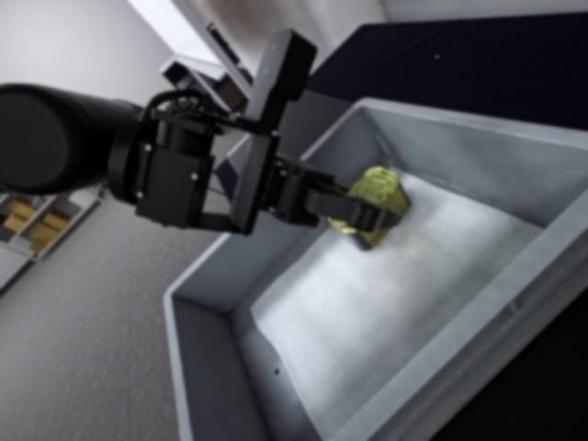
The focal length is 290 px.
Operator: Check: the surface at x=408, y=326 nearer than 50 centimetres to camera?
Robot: Yes
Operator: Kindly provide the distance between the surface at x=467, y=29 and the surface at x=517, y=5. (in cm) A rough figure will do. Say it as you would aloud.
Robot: Twelve centimetres
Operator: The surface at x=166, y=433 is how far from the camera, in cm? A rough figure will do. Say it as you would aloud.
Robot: One hundred thirty-three centimetres
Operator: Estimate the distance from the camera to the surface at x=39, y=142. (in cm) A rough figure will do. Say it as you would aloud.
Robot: Nineteen centimetres
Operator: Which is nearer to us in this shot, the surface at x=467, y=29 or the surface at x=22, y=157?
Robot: The surface at x=22, y=157
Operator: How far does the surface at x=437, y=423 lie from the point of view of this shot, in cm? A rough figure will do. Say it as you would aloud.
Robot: Twenty-four centimetres
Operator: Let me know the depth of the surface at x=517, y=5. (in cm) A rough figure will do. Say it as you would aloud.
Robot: Fifty-four centimetres
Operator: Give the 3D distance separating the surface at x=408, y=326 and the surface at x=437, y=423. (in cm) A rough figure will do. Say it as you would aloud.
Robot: Eight centimetres
